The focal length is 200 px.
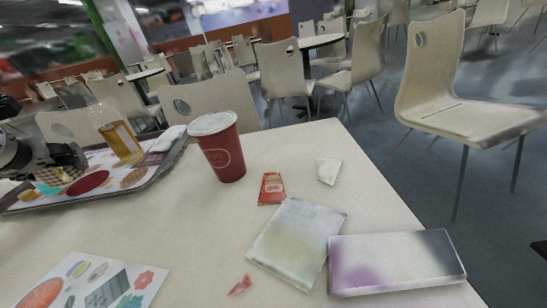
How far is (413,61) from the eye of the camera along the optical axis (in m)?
1.026

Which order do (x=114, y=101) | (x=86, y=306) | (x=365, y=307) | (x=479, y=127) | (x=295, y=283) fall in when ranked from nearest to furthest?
(x=365, y=307) → (x=295, y=283) → (x=86, y=306) → (x=114, y=101) → (x=479, y=127)

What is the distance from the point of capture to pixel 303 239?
0.268 metres

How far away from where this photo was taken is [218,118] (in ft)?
1.217

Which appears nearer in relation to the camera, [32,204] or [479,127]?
[32,204]

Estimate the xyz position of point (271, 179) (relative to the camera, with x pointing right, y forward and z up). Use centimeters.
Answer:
(-0.4, 38.4, -4.7)

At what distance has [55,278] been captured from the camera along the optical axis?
0.301 meters

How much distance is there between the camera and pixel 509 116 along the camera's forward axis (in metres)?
0.909

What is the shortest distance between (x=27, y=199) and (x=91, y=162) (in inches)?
5.86

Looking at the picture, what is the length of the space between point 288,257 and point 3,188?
74.3cm

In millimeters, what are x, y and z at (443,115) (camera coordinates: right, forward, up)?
(883, 1062, 202)

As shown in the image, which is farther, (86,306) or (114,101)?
(114,101)

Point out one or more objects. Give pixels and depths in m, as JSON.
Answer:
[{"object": "flat rectangular box", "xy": [379, 253], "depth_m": 0.229}, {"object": "chair", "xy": [441, 54], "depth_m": 1.075}, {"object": "flat square packet", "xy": [299, 228], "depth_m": 0.281}, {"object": "red paper cup", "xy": [227, 161], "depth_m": 0.375}, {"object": "small white tissue", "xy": [330, 173], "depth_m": 0.365}, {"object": "white napkin", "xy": [169, 136], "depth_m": 0.571}]

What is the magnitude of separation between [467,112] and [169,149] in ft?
4.470

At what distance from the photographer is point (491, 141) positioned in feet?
2.663

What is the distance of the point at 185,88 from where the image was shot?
790 millimetres

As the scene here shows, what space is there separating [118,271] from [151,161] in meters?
0.304

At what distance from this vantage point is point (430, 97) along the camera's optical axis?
1.183m
